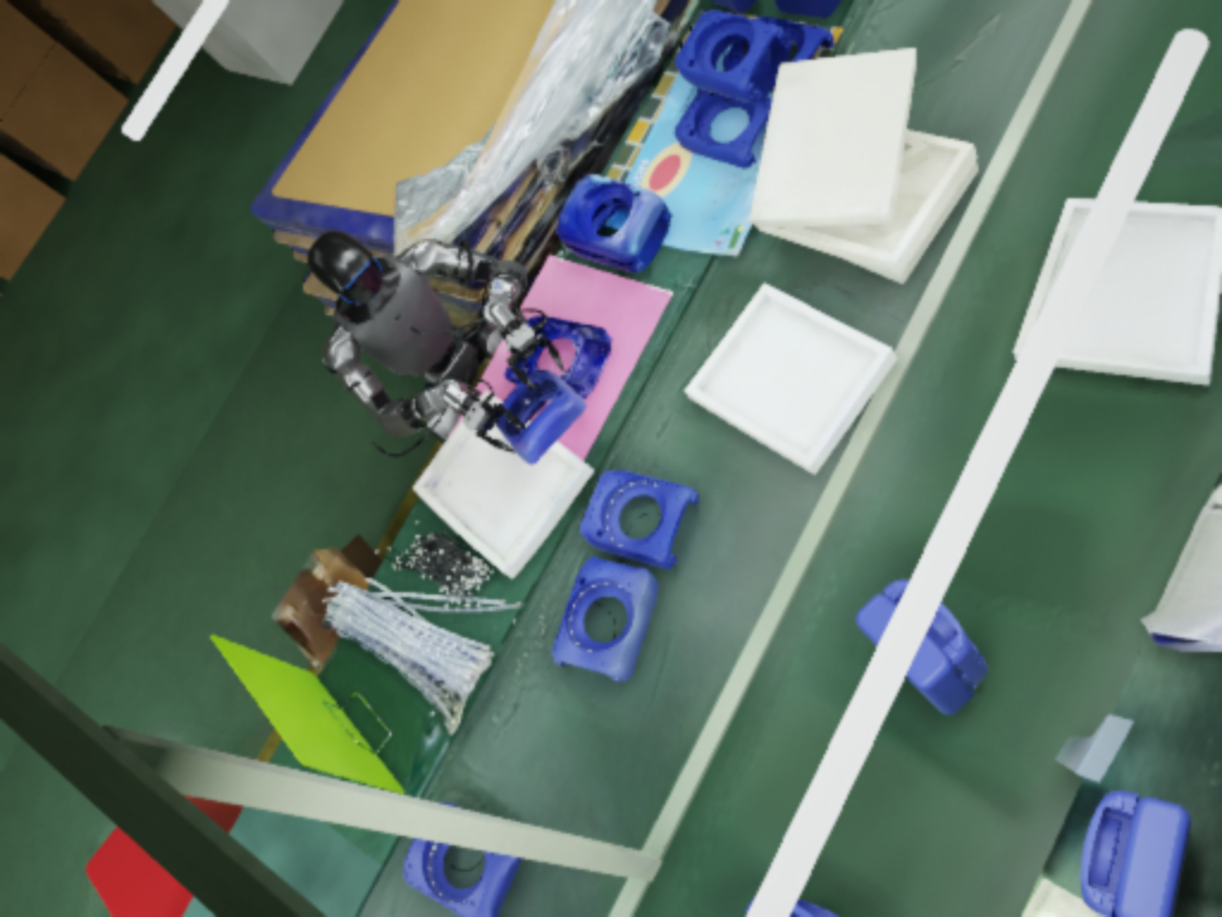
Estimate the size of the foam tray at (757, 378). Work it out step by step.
True size: about 28.9 cm
Opposite edges: (749, 436), (829, 317)
Apparent size = sqrt((829 - 749)^2 + (436 - 317)^2) = 143 px
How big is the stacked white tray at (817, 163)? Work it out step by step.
True size: about 36.5 cm
Opposite edges: (820, 226), (846, 55)
Apparent size = sqrt((846 - 820)^2 + (226 - 55)^2) = 173 px
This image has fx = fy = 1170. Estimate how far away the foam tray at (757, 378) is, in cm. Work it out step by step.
Depth = focal length * true size / apparent size = 1170 * 28.9 / 143 = 236.5 cm
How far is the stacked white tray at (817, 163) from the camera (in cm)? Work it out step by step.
Depth = focal length * true size / apparent size = 1170 * 36.5 / 173 = 246.8 cm
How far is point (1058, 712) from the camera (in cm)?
194.1
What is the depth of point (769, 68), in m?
2.654
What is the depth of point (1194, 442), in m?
2.010
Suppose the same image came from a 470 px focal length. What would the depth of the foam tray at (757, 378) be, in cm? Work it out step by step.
Depth = focal length * true size / apparent size = 470 * 28.9 / 143 = 95.0 cm
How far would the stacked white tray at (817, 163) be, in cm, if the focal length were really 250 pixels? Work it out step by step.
Depth = focal length * true size / apparent size = 250 * 36.5 / 173 = 52.7 cm
